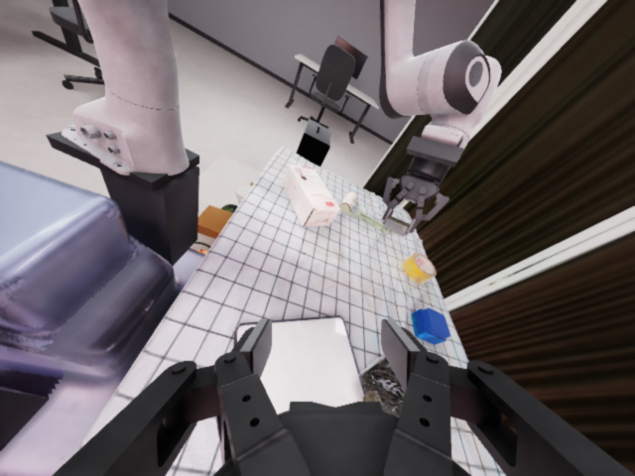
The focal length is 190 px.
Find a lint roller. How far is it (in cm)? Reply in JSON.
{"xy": [346, 201], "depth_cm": 69.8}
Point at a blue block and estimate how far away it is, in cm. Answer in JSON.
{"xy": [435, 326], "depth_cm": 47.1}
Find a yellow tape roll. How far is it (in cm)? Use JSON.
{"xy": [419, 262], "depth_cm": 68.8}
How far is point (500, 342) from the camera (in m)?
0.738
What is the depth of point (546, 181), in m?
0.721
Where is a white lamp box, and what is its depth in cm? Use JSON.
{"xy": [300, 185], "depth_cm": 57.4}
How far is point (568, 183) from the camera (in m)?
0.678
